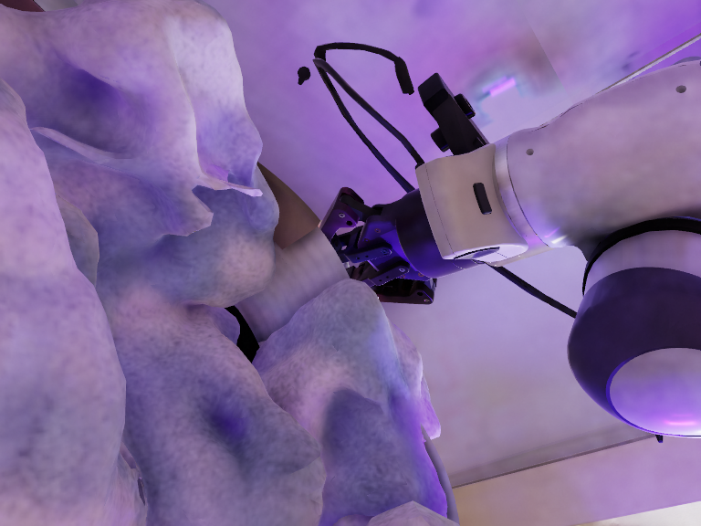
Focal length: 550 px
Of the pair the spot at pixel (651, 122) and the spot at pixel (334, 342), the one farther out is the spot at pixel (334, 342).
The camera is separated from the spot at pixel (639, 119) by 310 millimetres.
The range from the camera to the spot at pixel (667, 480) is 1092 millimetres.
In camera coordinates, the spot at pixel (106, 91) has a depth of 302 millimetres.
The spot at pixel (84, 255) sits 277 millimetres from the camera.
